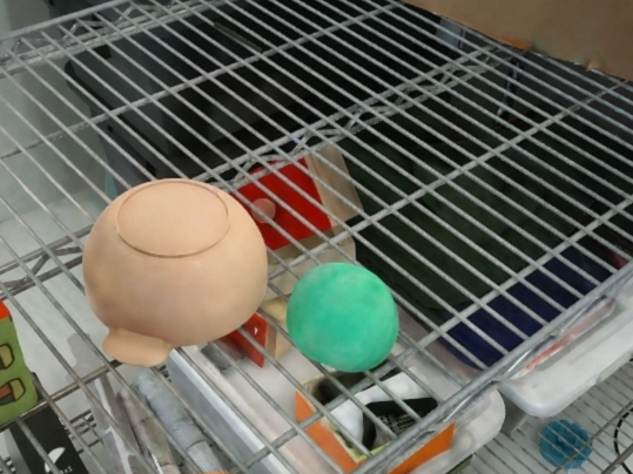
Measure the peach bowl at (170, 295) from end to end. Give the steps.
Real size: about 11.5 cm
Opposite edges: (85, 295), (262, 237)
Size in the image = sqrt((262 - 85)^2 + (295 - 237)^2) = 186 px
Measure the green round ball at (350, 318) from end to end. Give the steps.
Real size: about 6.6 cm
Opposite edges: (291, 294), (396, 338)
Size in the image = sqrt((396 - 291)^2 + (338 - 294)^2) = 114 px
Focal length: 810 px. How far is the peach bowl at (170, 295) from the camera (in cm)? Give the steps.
Distance from the camera = focal length * real size / size in the image = 810 * 11.5 / 186 = 50.1 cm
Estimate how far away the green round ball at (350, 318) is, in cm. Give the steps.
Distance from the camera = focal length * real size / size in the image = 810 * 6.6 / 114 = 46.9 cm
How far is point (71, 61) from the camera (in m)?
1.387
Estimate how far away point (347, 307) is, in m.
0.447
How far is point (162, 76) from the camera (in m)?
1.108
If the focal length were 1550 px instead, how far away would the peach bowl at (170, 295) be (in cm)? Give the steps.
Distance from the camera = focal length * real size / size in the image = 1550 * 11.5 / 186 = 95.8 cm
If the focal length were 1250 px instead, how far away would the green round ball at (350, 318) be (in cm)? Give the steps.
Distance from the camera = focal length * real size / size in the image = 1250 * 6.6 / 114 = 72.4 cm
